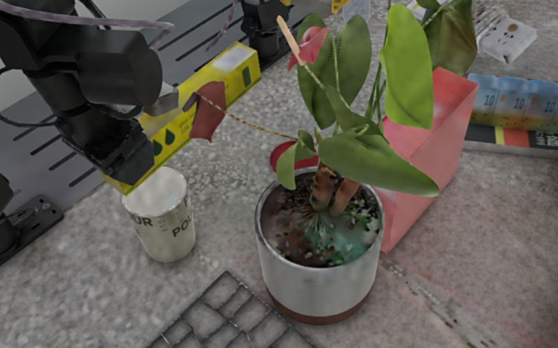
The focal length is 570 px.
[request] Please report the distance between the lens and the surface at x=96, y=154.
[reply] Depth: 0.625 m.
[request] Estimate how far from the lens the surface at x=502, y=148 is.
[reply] About 0.989 m from the camera.
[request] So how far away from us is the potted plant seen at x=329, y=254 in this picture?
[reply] The depth is 0.706 m.
